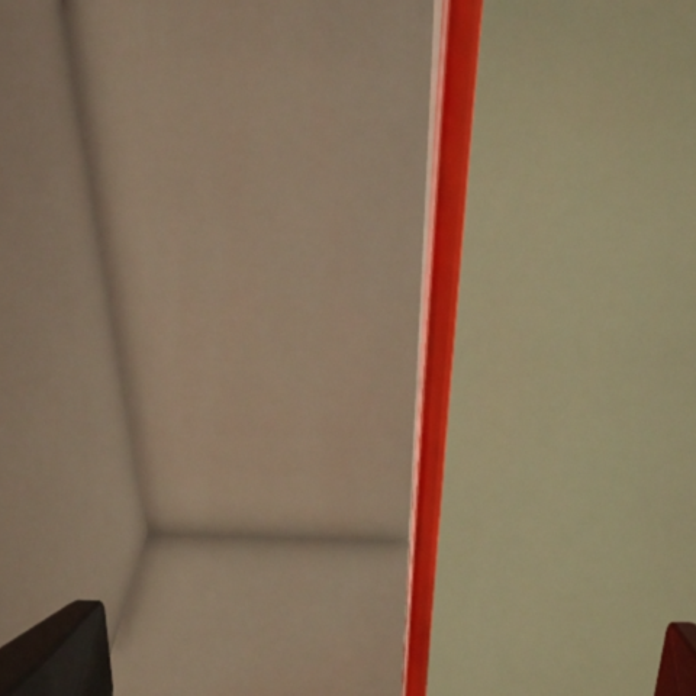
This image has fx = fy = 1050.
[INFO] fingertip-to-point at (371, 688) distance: 27.9 centimeters.
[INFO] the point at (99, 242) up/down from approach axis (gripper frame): 4.2 centimeters down.
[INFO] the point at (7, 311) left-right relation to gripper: Left.
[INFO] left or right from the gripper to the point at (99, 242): Left.
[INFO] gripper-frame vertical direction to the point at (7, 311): Down.
